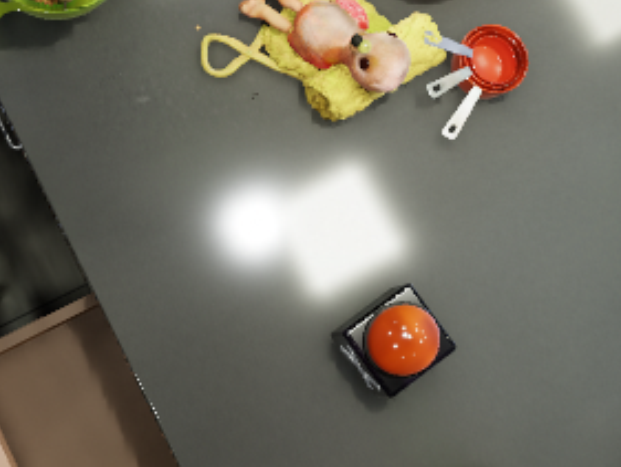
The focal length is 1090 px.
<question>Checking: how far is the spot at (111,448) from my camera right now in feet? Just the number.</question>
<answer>4.9</answer>
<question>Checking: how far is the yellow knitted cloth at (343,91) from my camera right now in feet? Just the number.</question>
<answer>4.6</answer>
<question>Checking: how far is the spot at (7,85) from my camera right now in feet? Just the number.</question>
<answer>4.5</answer>
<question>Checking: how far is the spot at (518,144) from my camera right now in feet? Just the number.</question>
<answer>5.0</answer>
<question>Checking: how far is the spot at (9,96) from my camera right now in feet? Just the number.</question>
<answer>4.5</answer>
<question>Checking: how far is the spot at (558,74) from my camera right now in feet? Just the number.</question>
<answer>5.1</answer>
